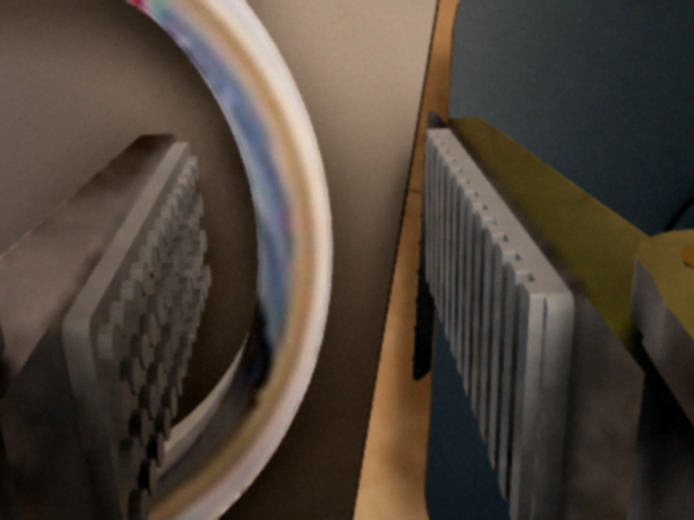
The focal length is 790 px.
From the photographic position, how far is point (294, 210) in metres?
0.097

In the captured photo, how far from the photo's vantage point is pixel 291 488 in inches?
5.08

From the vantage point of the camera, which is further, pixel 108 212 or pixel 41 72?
pixel 41 72

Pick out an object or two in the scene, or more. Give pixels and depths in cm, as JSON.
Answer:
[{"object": "white tape roll", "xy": [246, 410], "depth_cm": 10.1}]

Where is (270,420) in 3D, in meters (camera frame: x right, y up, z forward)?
(-0.010, -0.021, 0.101)

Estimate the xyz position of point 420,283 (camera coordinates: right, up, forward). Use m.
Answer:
(0.071, -0.023, 0.766)

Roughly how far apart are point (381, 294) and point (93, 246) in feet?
0.210

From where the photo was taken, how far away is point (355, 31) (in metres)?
0.118

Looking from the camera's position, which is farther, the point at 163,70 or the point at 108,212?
the point at 163,70

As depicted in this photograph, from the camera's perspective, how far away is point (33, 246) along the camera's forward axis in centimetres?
6.7

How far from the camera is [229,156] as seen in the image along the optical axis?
12.0cm

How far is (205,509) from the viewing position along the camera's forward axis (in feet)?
0.337

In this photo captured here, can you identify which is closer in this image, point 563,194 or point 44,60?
point 563,194

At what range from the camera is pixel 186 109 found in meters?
0.118

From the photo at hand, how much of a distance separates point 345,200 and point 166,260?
42 millimetres

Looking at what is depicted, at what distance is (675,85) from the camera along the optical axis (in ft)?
2.056

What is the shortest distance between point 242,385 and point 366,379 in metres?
0.031

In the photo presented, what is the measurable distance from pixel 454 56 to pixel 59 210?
1.877ft
